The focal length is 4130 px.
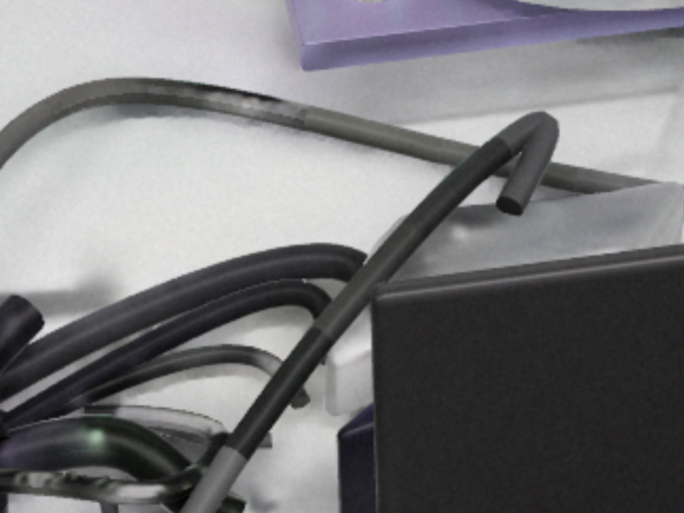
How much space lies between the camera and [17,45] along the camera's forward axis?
4.312ft

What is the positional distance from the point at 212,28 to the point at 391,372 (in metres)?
0.39

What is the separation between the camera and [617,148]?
50.77 inches

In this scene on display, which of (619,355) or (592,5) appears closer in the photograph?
(619,355)

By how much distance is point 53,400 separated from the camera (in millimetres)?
1204

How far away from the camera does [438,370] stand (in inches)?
37.56

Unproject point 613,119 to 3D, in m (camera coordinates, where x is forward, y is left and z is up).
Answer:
(1.298, -0.085, 0.043)

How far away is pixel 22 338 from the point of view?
120.4 cm

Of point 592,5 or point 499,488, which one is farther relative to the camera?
point 592,5

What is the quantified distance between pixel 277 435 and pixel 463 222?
84 millimetres

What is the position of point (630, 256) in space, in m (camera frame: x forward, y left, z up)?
(0.950, -0.066, 0.000)

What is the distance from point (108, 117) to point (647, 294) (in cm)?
37.4

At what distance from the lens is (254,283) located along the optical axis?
1.23m

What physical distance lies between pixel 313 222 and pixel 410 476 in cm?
30.5

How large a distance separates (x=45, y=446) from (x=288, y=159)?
0.15 metres

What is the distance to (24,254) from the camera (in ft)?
4.12

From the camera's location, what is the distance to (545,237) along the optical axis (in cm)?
121.7

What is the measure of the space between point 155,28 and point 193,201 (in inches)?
2.95

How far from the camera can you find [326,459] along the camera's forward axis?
120.7 centimetres

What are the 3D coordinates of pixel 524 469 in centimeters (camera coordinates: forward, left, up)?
(97.5, -4.3, -5.0)
